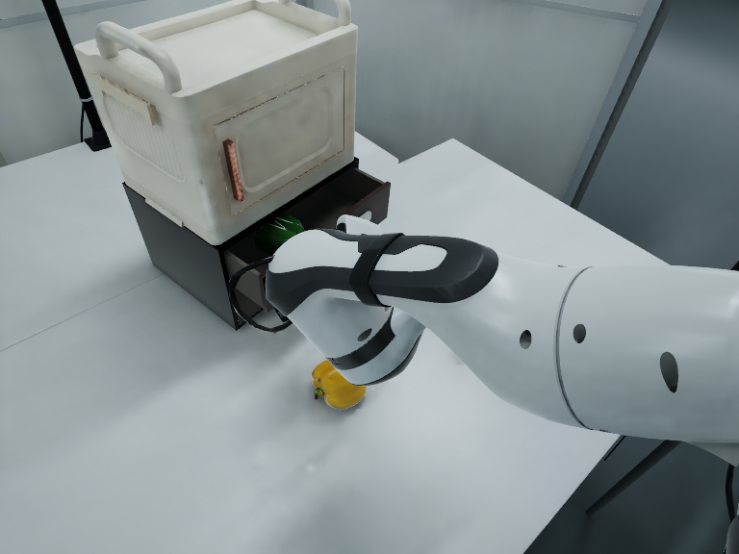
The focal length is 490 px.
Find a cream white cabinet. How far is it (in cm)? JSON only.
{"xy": [167, 87], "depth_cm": 58.7}
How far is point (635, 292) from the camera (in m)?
0.277
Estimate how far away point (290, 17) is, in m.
0.830
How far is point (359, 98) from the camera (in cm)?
173.2
